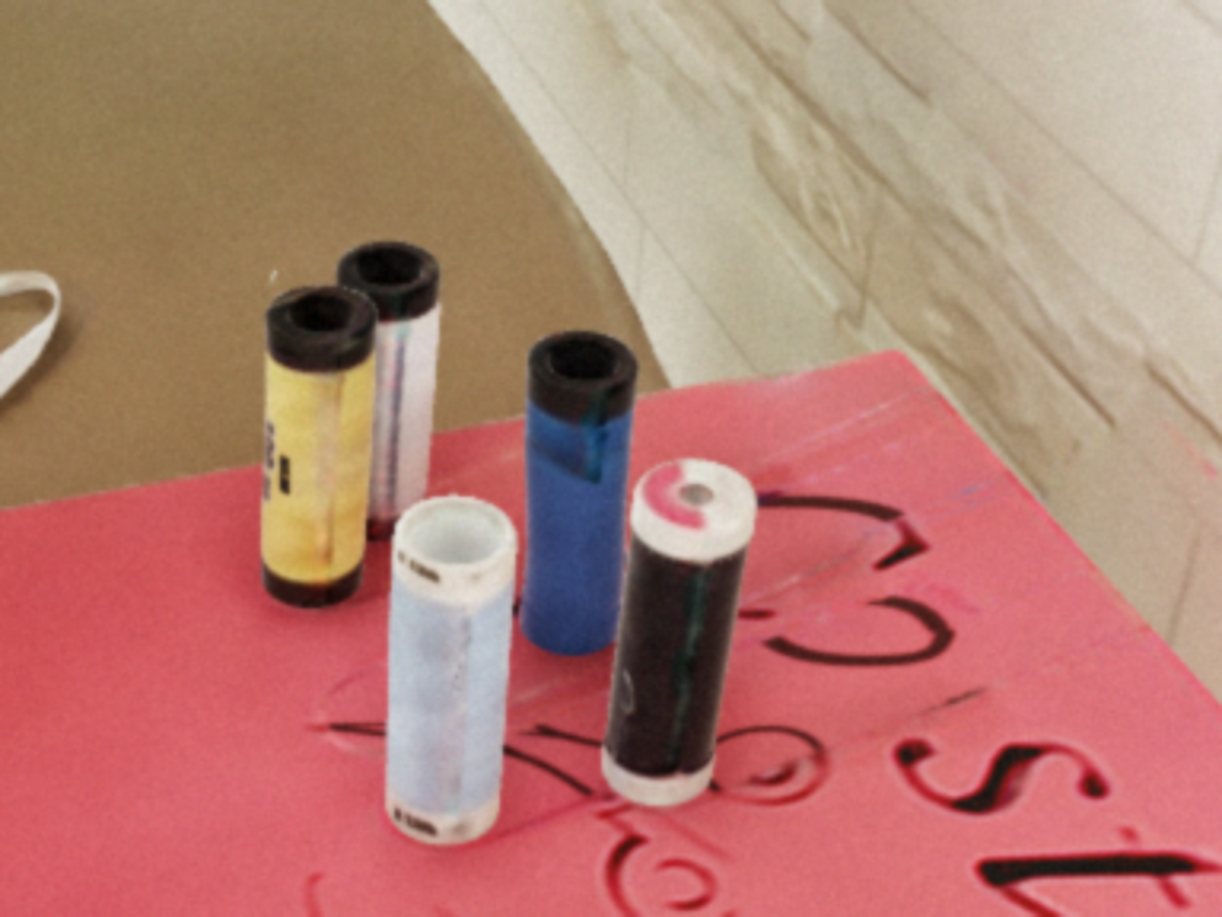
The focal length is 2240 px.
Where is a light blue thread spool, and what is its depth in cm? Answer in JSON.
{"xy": [443, 612], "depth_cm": 32.8}
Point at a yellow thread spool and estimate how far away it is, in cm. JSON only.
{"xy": [329, 536], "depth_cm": 39.2}
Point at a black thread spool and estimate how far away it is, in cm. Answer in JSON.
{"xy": [688, 577], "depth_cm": 33.7}
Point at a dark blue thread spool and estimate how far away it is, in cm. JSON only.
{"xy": [577, 565], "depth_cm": 38.2}
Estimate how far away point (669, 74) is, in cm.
82.3
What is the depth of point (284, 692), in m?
0.383
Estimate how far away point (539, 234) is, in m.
0.613
